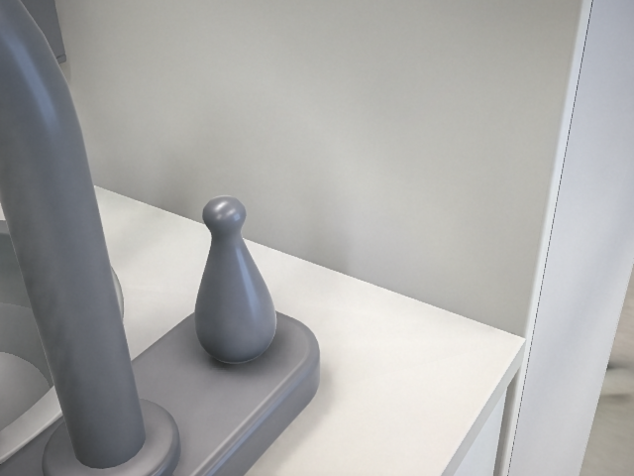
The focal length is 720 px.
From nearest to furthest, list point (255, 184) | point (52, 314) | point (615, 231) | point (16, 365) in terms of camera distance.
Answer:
point (52, 314)
point (255, 184)
point (16, 365)
point (615, 231)

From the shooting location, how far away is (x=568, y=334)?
33.2 cm

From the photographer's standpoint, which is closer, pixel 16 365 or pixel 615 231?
pixel 16 365

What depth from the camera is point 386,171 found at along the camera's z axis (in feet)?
0.82

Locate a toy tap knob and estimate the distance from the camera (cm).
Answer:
(235, 318), 20.8 cm

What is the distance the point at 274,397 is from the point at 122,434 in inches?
1.86

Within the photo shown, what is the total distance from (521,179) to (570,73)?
3.7 centimetres

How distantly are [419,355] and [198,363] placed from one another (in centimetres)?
7.5

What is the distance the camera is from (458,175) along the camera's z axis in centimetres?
23.6

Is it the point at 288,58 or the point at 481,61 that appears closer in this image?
the point at 481,61

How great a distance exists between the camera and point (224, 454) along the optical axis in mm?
191

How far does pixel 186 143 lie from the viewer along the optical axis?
30.2 centimetres

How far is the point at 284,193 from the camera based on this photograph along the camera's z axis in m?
0.28

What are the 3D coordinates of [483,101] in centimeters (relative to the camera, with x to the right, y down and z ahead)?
(5.0, -4.1, 21.9)

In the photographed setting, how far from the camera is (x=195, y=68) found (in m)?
0.28

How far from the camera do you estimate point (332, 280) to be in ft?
0.93

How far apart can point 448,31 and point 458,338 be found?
103mm

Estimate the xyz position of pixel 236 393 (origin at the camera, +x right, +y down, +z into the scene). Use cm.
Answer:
(-2.3, 4.5, 20.9)
